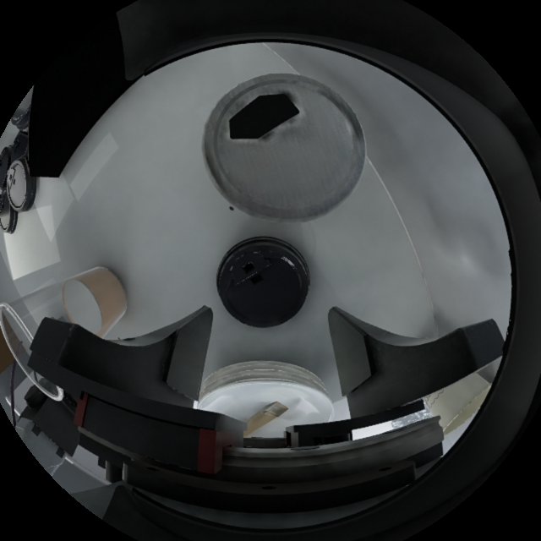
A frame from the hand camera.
If I wanted my jaws lined up with the black lid at (256, 291), how far would I slide sideways?
Close to 0.012 meters to the left.

How much left-right adjustment before the fingers are lined up with pixel (420, 196)?
Something like 0.126 meters to the right.

Quick one: is pixel (219, 347) leftward of the tool tip?
Yes

Test item: indicate whether pixel (445, 140) is located left or right of the gripper.
It's right for pixel (445, 140).

After going 0.02 meters forward, am I still short of the black lid at (256, 291)?
Yes

